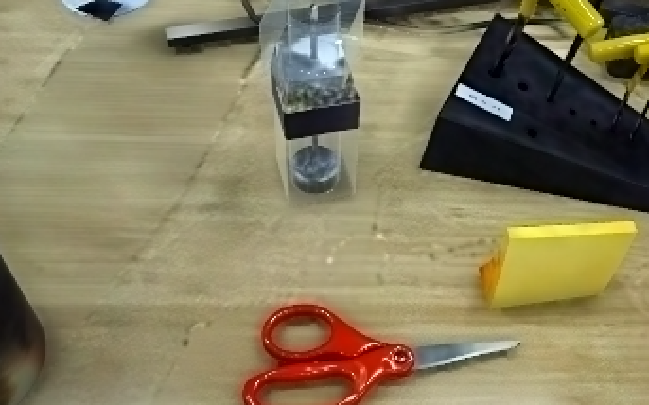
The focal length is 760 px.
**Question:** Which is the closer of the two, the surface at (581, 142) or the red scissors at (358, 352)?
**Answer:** the red scissors at (358, 352)

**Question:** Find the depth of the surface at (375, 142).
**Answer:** 56.1cm

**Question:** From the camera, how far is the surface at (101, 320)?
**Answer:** 47.6cm

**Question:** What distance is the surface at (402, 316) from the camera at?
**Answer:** 47.5cm

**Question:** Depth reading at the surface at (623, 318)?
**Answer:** 47.2cm

